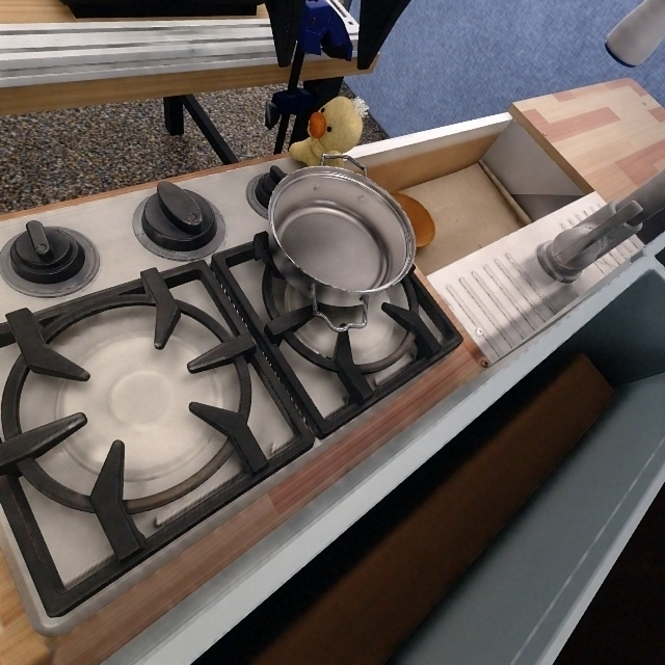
Input: does the yellow stuffed duck at column 335, row 123 sit closer to the lens than the tap lever at column 574, row 241 does
Return a boolean.
Output: true
Input: How far back is pixel column 134, row 166 relative to the silver metal pot at column 328, row 245, as seen by the camera in centimeters? Digits only.
Output: 65.7
Input: distance camera the tap spout at column 631, row 33
I need it in centimeters. Digits only.
Output: 29.6
Input: In this photo, does the stove knob at column 175, row 215 lie less than 10 cm from the point the shot was taken from? Return a boolean.
Output: false
Input: Which one is more in the foreground, pixel column 116, row 544 or pixel column 662, row 155?
Output: pixel column 116, row 544
Input: Pixel column 392, row 627 and pixel column 2, row 522: which one is nearer to the camera?
Output: pixel column 392, row 627
Input: How far off is pixel column 150, row 436 from whoever took this picture in centimeters? Digits only.
Output: 19.9
